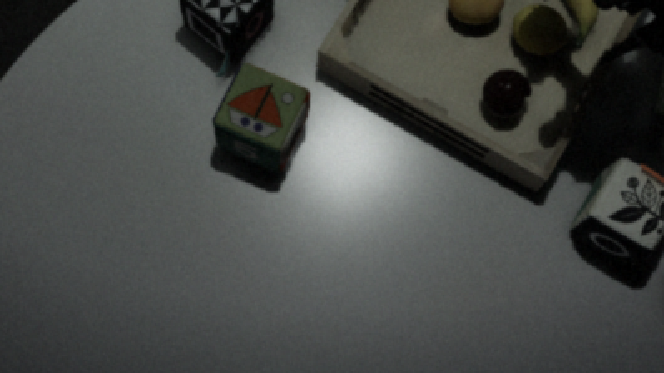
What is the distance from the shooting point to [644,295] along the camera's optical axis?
3.827 feet

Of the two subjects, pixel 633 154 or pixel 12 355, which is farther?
pixel 633 154

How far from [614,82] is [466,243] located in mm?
251

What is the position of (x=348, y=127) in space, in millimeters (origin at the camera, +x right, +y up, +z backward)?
(18, 65, -1202)

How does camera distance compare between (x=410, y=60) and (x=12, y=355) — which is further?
(x=410, y=60)

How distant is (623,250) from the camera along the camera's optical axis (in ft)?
3.68

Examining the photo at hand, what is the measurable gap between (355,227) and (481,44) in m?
0.25

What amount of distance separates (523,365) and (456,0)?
0.40 meters

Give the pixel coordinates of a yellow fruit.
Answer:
(530, 22)

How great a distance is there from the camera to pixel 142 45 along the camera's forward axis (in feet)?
3.99

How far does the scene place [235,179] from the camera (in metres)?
1.18

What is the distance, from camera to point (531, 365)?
1.15 meters

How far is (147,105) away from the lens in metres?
1.20

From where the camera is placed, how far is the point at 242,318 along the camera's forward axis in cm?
114.8

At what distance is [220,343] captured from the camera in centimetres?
114.1

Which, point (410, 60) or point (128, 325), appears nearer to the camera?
point (128, 325)

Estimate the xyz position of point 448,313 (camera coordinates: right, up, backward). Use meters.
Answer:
(0.123, -0.134, -1.155)

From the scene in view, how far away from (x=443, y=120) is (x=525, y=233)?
153mm
